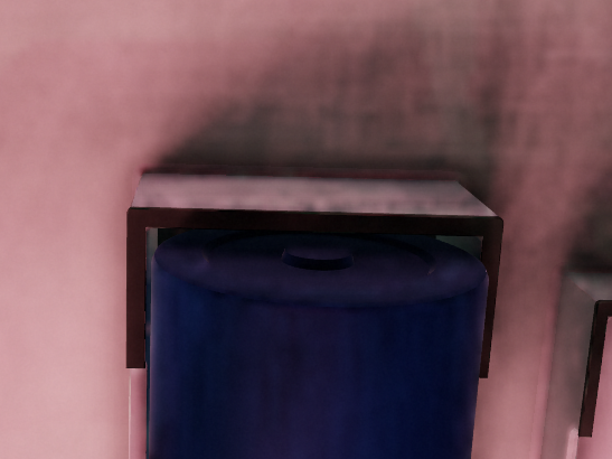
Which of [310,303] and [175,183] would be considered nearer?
[310,303]

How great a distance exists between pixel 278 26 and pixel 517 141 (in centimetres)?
3.2

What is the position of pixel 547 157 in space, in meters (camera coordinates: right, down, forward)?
(0.029, -0.009, 0.127)

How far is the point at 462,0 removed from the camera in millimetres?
122

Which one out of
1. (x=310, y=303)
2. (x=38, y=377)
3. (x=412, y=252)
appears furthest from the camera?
(x=38, y=377)

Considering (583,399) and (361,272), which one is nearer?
(361,272)

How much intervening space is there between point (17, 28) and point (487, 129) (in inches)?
2.25

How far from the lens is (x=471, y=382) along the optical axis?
0.098 meters

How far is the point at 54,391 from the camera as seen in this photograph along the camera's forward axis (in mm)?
129

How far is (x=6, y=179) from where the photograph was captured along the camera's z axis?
0.400ft

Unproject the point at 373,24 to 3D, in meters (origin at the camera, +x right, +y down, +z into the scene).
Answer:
(0.008, -0.024, 0.121)

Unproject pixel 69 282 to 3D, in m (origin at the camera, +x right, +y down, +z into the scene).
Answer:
(-0.029, 0.007, 0.126)

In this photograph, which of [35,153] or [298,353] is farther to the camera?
[35,153]

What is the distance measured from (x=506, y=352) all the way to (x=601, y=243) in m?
0.018

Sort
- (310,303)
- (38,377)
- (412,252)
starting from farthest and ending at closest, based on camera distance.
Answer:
(38,377) > (412,252) > (310,303)

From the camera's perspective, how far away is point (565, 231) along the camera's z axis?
129mm

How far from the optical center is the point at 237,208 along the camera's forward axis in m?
0.105

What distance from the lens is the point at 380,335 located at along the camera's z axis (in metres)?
0.088

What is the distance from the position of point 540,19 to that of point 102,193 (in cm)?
5.6

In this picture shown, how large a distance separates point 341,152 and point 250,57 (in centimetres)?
1.6

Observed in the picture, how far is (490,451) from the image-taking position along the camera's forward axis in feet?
0.446

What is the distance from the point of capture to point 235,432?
0.091m
